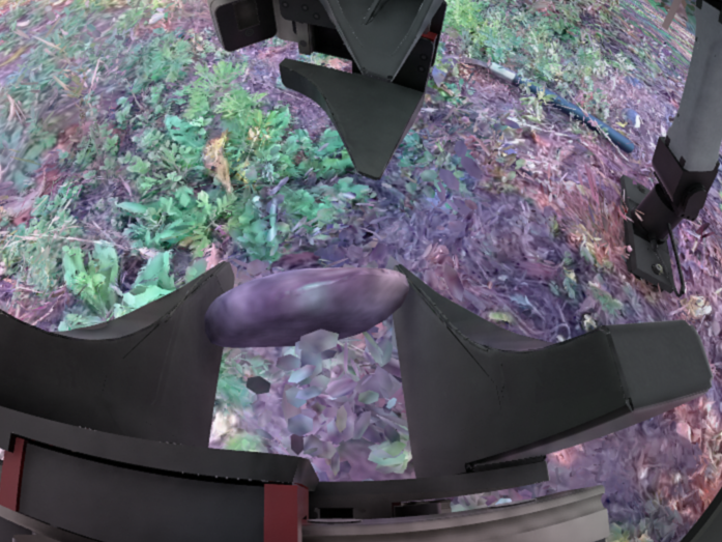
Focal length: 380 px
### So how far away from us is the smooth stone @ 304,297 in this picture?
9.6 centimetres

### In this image, which is closer: the surface at 604,481 or the surface at 334,111?
the surface at 334,111

### In three-dimensional space, how far apart are the smooth stone @ 304,297 and the surface at 484,153?
47.7 centimetres

### For the log: distance between the surface at 329,115 and the surface at 145,314?
17.5 centimetres

### what is distance of the surface at 484,153 to the camera
50.0 centimetres

